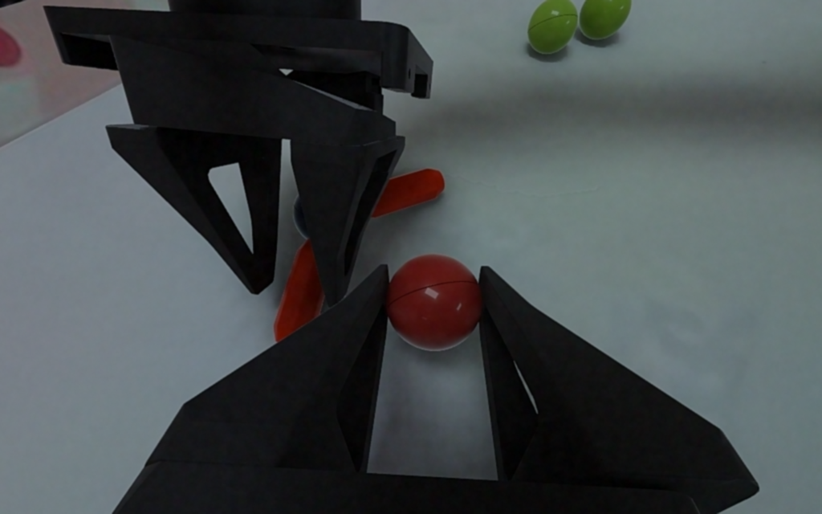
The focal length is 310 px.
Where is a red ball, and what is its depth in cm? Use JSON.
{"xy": [437, 291], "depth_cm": 9.7}
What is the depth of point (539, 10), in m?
0.225
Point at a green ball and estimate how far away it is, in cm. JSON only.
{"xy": [560, 22], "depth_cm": 22.0}
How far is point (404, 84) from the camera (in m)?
0.079
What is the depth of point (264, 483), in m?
0.038
